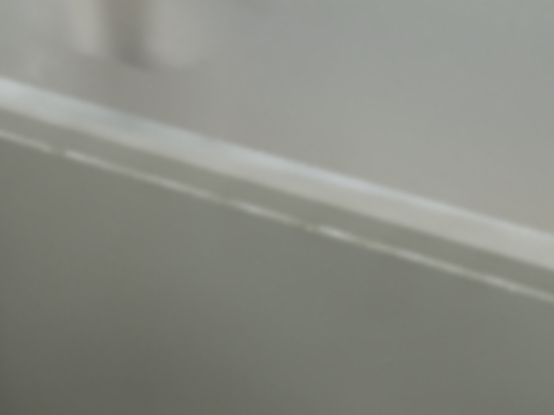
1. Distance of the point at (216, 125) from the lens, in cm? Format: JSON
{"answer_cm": 72.6}
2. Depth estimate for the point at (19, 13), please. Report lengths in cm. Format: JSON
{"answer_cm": 74.3}
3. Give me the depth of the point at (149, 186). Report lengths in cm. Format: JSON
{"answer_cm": 72.8}
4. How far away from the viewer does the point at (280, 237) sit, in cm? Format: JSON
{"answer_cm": 71.0}
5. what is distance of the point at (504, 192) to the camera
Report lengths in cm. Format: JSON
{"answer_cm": 67.7}
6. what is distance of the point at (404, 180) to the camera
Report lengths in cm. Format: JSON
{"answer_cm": 69.6}
